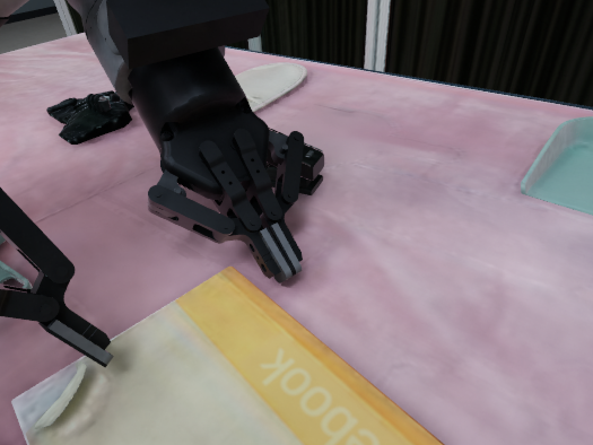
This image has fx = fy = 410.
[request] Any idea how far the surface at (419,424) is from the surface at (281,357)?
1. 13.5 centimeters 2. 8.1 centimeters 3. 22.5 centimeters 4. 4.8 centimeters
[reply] 2. 8.1 centimeters
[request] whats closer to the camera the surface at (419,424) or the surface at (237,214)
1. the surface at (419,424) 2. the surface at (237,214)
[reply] 1. the surface at (419,424)
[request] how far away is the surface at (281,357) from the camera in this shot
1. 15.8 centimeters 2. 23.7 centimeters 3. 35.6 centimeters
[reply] 2. 23.7 centimeters
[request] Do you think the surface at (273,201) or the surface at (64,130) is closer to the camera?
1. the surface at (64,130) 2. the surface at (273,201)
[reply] 2. the surface at (273,201)
